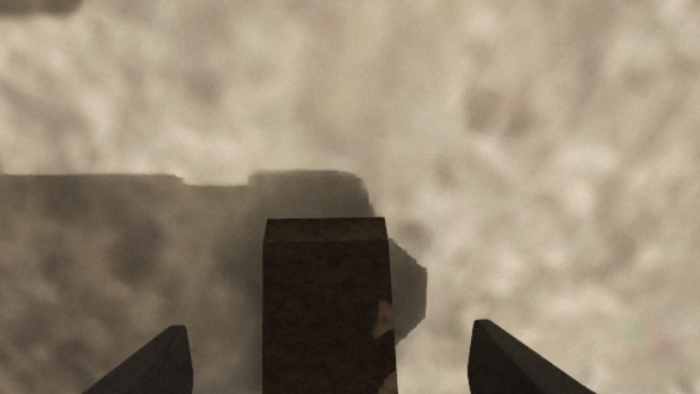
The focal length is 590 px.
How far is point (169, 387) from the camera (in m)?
0.10
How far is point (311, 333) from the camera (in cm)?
12.8
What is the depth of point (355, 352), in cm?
13.2
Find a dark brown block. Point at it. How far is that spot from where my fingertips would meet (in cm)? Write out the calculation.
Where the fingertips would meet: pixel (331, 347), depth ≈ 11.5 cm
Dark brown block: pixel (332, 346), depth ≈ 13.0 cm
Ahead = object depth - fingertip depth = 13.0 - 11.5 = 1.5 cm
Right of the fingertips ≈ 0.0 cm
Down from the fingertips ≈ 0.4 cm
Total distance = √(ahead² + right² + down²) = √(1.5² + 0.0² + 0.4²) = 1.6 cm
